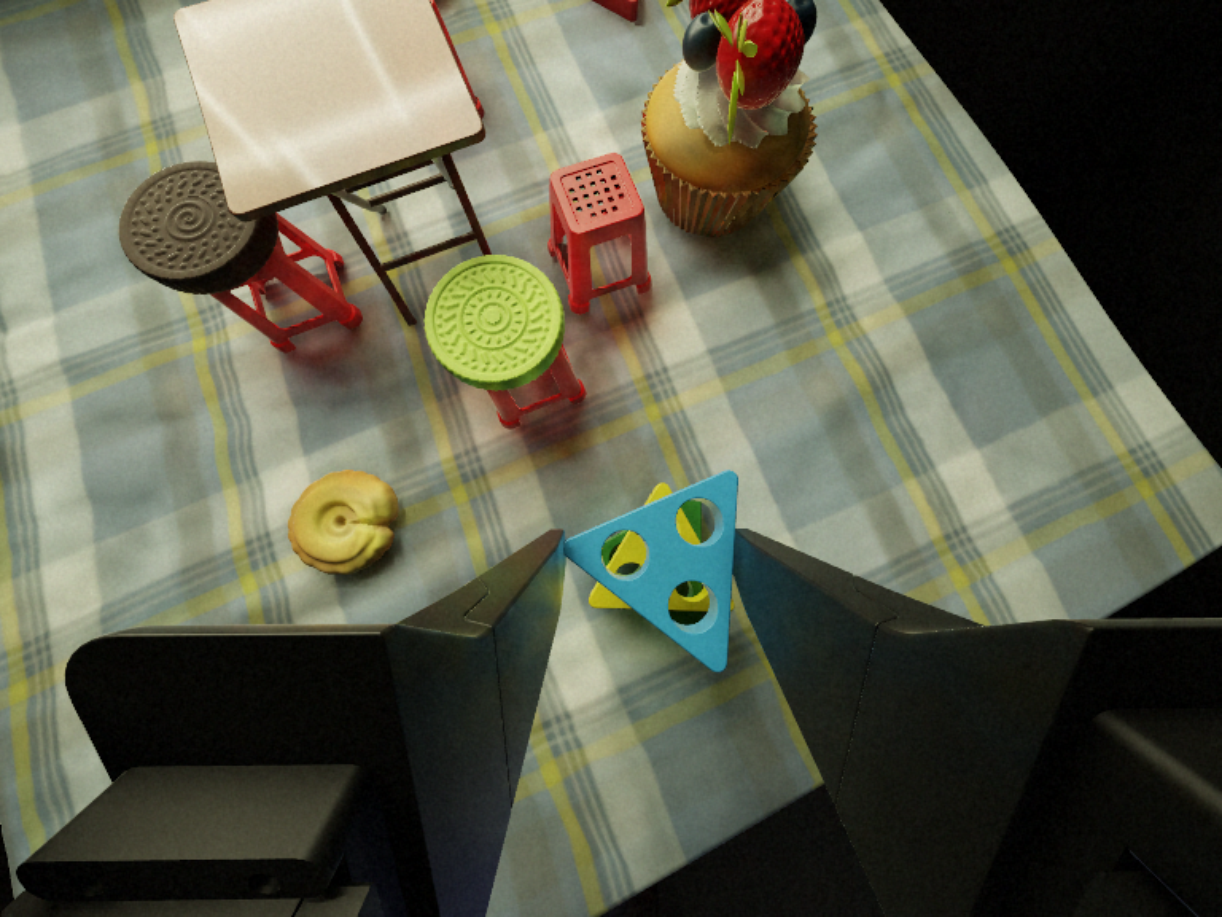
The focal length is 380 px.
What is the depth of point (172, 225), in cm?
12.5
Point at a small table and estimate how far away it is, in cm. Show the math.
Location: (334, 99)
Edges: (222, 188), (478, 114)
Apparent span = sqrt((478 - 222)^2 + (188 - 114)^2) = 266 px
Real span: about 7.0 cm
Distance from the camera = focal length * real span / apparent span = 380 * 7.0 / 266 = 10.0 cm
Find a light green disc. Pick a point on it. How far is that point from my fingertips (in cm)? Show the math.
Where the fingertips would meet: pixel (643, 549), depth: about 10.8 cm
Light green disc: pixel (470, 317), depth: about 12.1 cm
Forward = object depth - fingertip depth = 12.1 - 10.8 = 1.3 cm
Right of the fingertips: about -5.4 cm
Down from the fingertips: about -6.9 cm
Distance = sqrt(forward^2 + right^2 + down^2) = sqrt(1.3^2 + (-5.4)^2 + (-6.9)^2) = 8.9 cm
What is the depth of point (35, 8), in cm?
20.1
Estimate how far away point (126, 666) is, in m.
0.033
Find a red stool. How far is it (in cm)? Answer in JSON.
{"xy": [293, 276], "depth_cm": 14.2}
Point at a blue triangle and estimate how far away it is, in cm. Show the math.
Location: (654, 596)
Edges: (574, 562), (733, 572)
Apparent span = sqrt((733 - 574)^2 + (572 - 562)^2) = 159 px
Real span: about 4.2 cm
Distance from the camera = focal length * real span / apparent span = 380 * 4.2 / 159 = 10.0 cm
